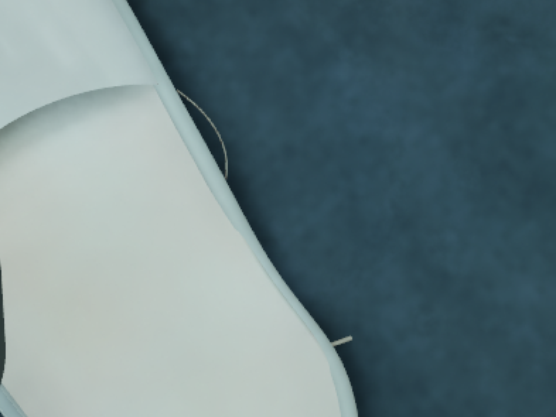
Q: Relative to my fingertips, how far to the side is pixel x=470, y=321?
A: Right: 0.049 metres.
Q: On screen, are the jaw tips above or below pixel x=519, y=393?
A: Above.
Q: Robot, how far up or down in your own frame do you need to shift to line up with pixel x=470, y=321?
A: Down: 0.051 metres.
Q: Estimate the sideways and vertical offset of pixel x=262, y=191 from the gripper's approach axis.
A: Left: 0.008 metres, down: 0.019 metres.
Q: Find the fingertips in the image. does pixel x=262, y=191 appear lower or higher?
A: Higher.
